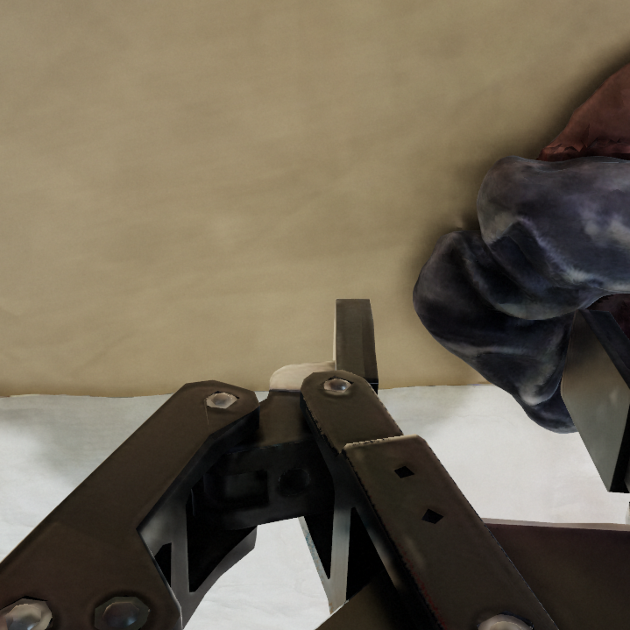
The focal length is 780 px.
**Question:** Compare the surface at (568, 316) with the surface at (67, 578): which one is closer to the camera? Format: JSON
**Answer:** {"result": "surface at (67, 578)"}

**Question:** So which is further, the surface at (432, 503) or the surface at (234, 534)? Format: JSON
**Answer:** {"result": "surface at (234, 534)"}

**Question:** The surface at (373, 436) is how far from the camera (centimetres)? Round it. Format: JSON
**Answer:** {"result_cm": 11}

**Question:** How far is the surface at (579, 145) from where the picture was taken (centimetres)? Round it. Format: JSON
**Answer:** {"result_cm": 17}

